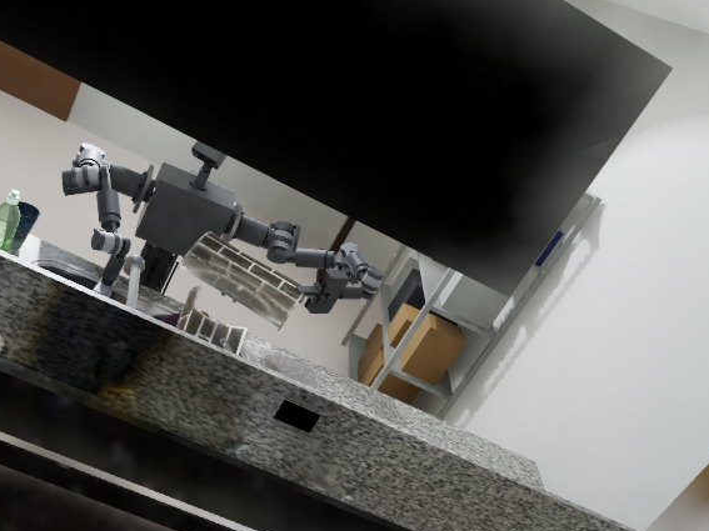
Does the metal tap spout at (x=136, y=264) appear deeper in the image than point (x=408, y=103)?
(1) No
(2) Yes
=> 2
Does the green dish soap bottle at (x=9, y=220) appear deeper in the image than point (x=468, y=319)?
(1) No
(2) Yes
=> 1
Does point (x=374, y=466) appear deeper in the image than point (x=95, y=153)?
(1) Yes
(2) No
=> 2
Does the curved panel at (x=245, y=289) appear deeper in the image than point (x=318, y=165)?
(1) Yes
(2) No
=> 1
Does point (x=635, y=317) appear deeper in the image than point (x=231, y=377)?
(1) No
(2) Yes
=> 2
